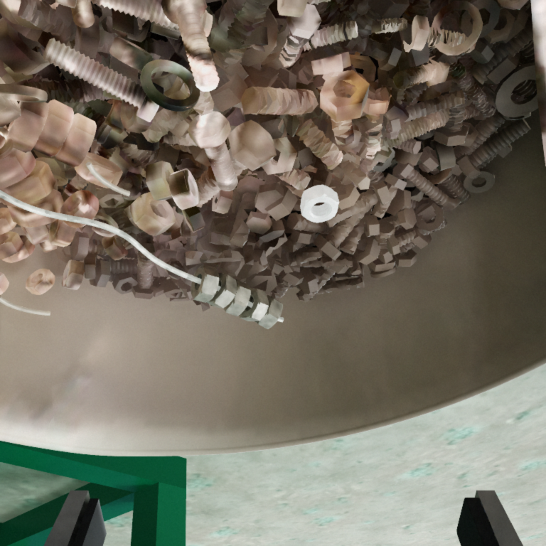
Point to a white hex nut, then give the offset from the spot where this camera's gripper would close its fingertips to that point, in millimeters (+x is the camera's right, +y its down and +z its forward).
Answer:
(320, 190), offset (15, -86, 71)

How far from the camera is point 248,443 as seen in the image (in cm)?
28.3

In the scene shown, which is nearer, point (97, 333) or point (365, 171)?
point (365, 171)

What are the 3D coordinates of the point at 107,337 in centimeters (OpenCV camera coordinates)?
(-8.6, 3.3, 27.2)

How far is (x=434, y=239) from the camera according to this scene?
27.4 centimetres

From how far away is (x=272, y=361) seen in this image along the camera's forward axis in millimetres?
296

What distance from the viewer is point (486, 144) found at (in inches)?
9.08

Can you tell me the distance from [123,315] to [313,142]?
0.466ft

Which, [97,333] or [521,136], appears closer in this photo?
[521,136]

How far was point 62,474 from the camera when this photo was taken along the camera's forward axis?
455 millimetres

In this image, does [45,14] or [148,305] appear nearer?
[45,14]

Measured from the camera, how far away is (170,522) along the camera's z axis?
0.481m

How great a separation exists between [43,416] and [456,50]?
23.2 cm

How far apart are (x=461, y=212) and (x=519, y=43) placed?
9.0 cm

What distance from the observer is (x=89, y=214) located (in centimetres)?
19.4

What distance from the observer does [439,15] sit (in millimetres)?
184

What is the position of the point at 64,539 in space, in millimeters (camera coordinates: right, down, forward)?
(-43, 55, 108)
